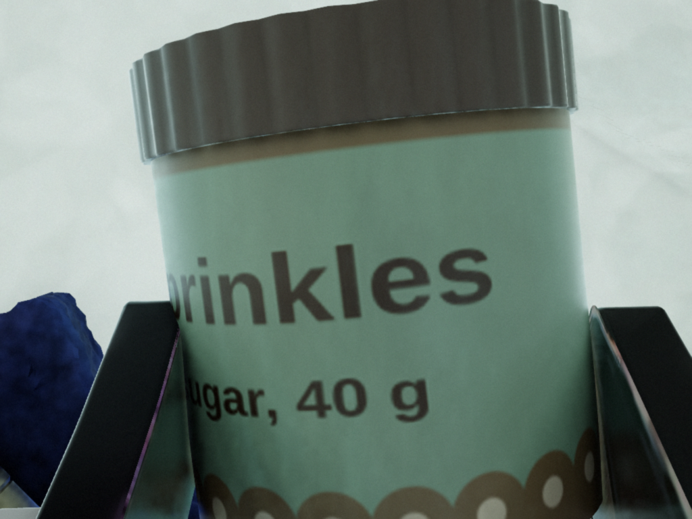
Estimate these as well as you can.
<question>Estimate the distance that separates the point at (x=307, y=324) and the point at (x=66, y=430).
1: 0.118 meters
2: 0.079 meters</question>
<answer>2</answer>
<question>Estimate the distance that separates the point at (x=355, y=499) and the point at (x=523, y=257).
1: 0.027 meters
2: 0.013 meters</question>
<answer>1</answer>
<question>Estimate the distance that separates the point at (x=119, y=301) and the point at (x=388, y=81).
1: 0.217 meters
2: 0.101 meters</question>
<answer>2</answer>
